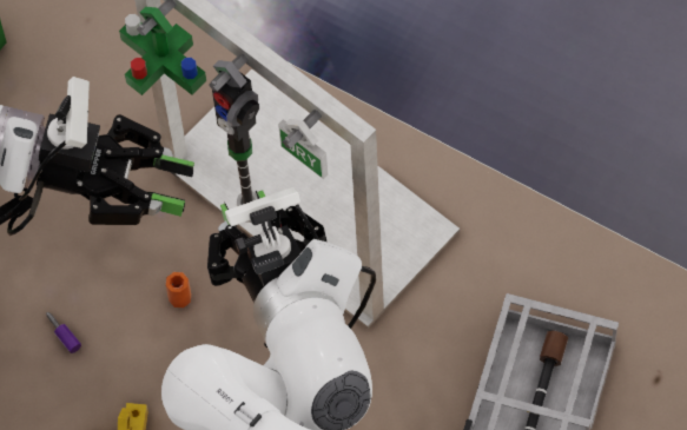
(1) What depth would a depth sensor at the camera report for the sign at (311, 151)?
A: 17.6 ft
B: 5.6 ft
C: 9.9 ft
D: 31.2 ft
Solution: C
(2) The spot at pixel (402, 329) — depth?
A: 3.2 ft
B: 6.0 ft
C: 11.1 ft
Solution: C
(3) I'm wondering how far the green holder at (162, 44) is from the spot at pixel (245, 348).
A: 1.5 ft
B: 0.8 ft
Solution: A
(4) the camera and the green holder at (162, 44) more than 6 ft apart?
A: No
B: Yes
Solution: B
